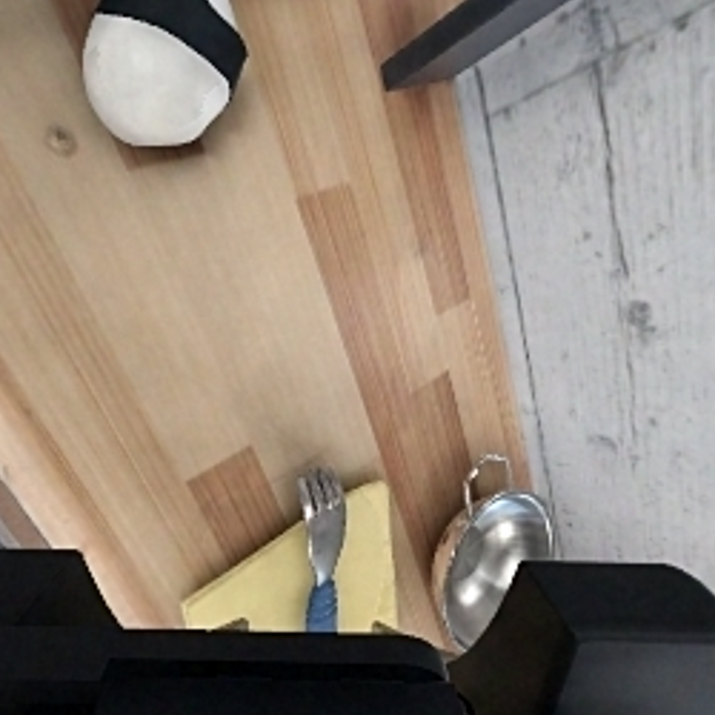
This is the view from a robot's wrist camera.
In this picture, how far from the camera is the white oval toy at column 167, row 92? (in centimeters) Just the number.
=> 13.4
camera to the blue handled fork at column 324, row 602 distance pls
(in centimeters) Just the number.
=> 17.5
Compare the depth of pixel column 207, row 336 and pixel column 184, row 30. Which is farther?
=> pixel column 207, row 336
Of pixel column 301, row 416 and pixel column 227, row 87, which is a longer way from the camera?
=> pixel column 301, row 416
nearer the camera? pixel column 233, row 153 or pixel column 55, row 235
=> pixel column 55, row 235
